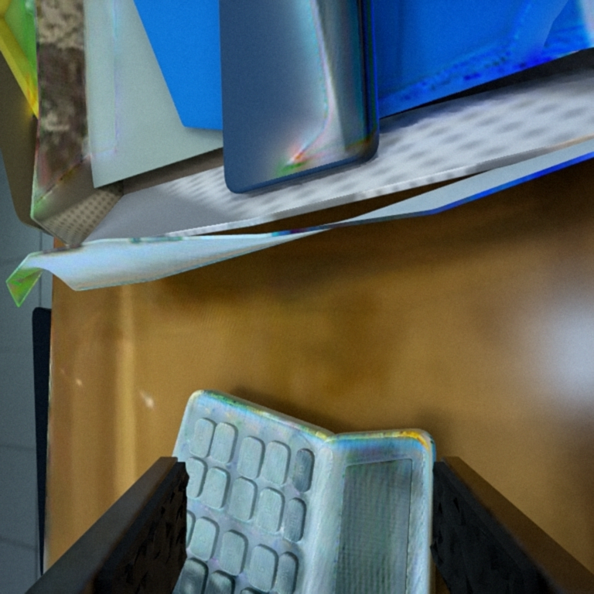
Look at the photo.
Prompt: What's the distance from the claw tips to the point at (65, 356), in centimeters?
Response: approx 25.8 cm

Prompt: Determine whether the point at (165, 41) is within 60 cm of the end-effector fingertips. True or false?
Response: True.

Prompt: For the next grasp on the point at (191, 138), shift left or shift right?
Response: For the point at (191, 138), it's left.

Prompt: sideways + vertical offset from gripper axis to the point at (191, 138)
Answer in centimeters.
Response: Shift 5.2 cm left and 12.0 cm up.

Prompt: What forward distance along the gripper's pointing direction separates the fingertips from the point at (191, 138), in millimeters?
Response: Estimated 143 mm.

